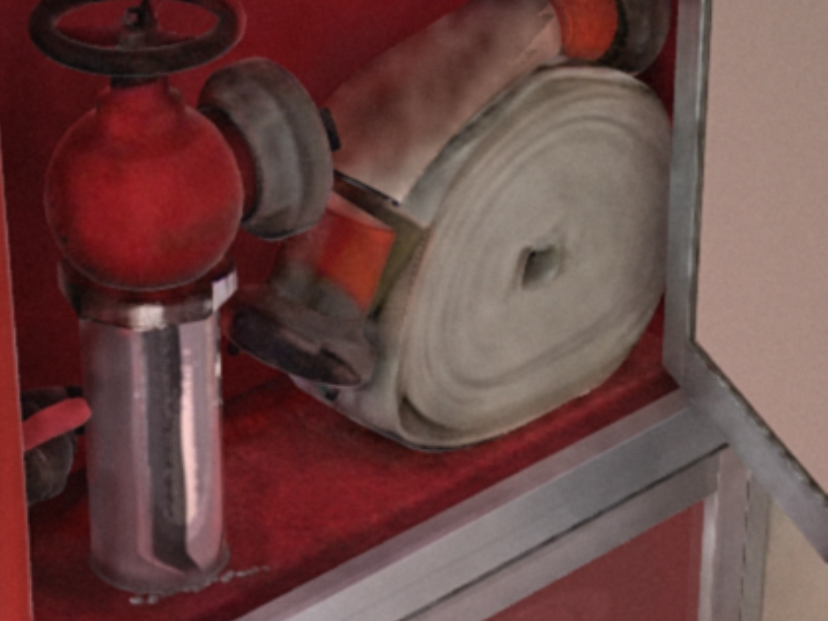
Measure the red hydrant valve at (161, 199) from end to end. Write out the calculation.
True span: about 16.7 cm
Opposite edges: (47, 216), (332, 174)
Apparent span = sqrt((332 - 47)^2 + (216 - 174)^2) = 288 px
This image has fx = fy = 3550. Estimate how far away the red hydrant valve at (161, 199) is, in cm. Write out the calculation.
Depth = focal length * true span / apparent span = 3550 * 16.7 / 288 = 205.9 cm
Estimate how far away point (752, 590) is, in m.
2.435
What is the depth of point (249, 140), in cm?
202.6
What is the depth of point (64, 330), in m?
2.188
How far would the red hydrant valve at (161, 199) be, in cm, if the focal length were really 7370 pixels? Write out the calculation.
Depth = focal length * true span / apparent span = 7370 * 16.7 / 288 = 427.4 cm
